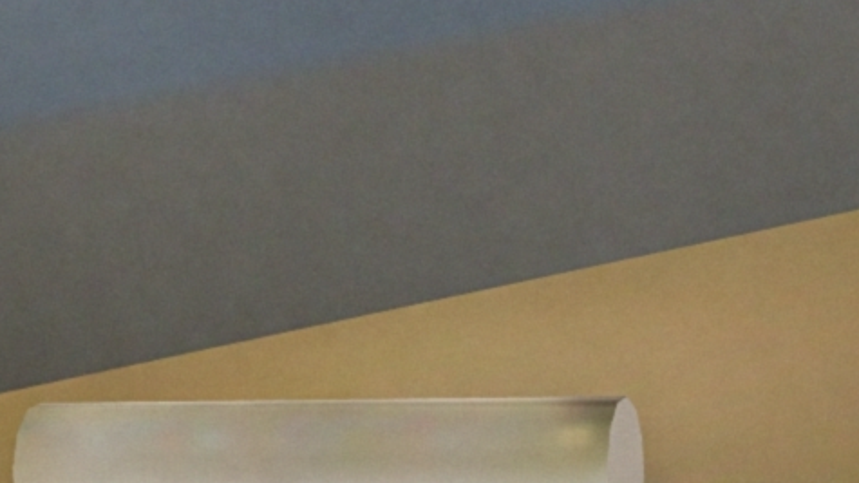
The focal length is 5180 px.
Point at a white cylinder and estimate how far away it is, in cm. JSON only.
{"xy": [149, 467], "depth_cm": 49.0}
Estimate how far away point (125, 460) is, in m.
0.491
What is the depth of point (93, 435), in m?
0.493
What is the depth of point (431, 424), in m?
0.483
